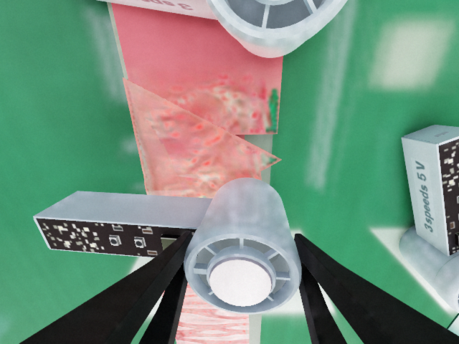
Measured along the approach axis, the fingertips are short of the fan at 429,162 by 5 centimetres.
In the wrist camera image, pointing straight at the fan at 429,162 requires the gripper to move up.
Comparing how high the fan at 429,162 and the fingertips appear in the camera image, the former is higher.
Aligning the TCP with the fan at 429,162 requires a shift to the right.
